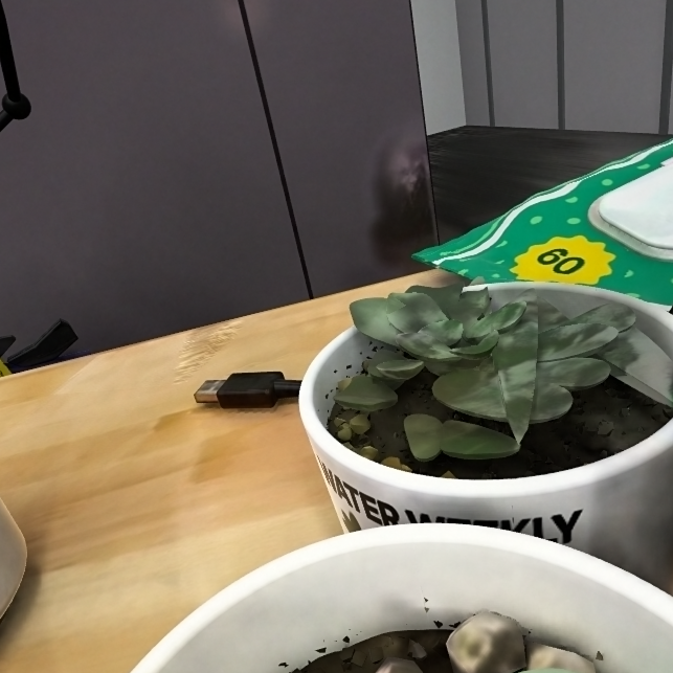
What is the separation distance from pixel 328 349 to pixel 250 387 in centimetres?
9.8

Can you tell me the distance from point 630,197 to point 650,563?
205 millimetres

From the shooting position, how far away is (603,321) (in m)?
0.121

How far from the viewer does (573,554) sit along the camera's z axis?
7.2 centimetres

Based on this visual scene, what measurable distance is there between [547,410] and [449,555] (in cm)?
3.1

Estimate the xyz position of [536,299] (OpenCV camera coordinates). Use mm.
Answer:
(49, -9, 139)

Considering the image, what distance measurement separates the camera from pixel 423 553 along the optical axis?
0.081 meters

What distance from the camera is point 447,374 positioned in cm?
11.9

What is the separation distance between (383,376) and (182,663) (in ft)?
0.222

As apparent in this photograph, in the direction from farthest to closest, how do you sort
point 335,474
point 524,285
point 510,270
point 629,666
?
1. point 510,270
2. point 524,285
3. point 335,474
4. point 629,666

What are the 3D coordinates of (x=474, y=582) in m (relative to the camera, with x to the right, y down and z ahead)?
(0.020, 0.036, 0.081)

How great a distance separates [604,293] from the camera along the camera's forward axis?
135mm

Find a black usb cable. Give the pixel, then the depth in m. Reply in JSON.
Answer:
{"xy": [229, 393], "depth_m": 0.230}

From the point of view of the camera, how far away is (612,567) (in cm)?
6.9

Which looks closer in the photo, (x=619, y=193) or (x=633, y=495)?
(x=633, y=495)

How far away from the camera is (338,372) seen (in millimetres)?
141

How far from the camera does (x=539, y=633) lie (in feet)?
0.260

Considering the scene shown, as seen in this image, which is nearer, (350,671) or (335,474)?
(350,671)
